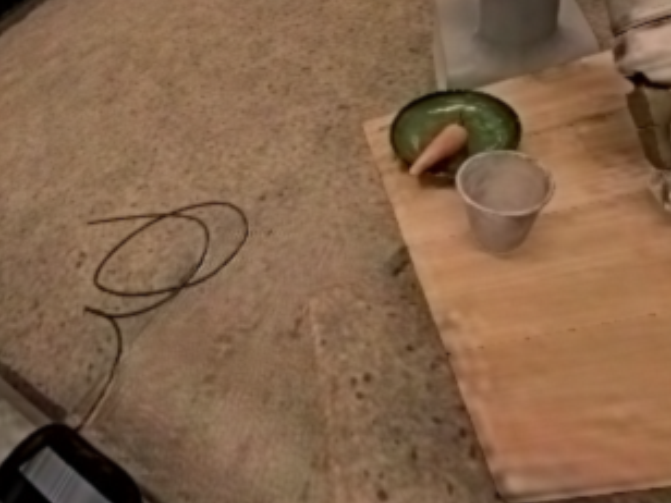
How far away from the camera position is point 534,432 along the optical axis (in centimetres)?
55.0

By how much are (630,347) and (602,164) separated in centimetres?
26.8

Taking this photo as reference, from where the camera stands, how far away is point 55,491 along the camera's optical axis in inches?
22.07

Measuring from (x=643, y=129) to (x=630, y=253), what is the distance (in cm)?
15.8

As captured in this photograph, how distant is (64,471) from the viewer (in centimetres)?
57.0

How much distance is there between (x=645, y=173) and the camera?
67.5 centimetres

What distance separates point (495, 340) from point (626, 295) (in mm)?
160

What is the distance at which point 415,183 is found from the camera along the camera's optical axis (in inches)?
28.80

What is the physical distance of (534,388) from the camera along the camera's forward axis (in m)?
0.568

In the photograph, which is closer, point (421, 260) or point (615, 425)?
point (615, 425)

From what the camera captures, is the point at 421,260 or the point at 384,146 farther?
the point at 384,146

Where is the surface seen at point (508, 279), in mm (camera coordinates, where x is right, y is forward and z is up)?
(211, 631, -18)

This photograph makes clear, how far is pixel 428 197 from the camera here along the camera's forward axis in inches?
28.14

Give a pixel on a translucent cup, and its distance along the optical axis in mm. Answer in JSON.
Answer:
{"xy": [515, 197], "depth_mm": 632}

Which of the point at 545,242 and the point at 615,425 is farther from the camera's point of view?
the point at 545,242

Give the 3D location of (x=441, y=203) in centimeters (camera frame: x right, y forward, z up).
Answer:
(15.2, 70.5, 9.1)

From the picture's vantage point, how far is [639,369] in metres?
0.564

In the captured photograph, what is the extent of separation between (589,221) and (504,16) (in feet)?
2.013
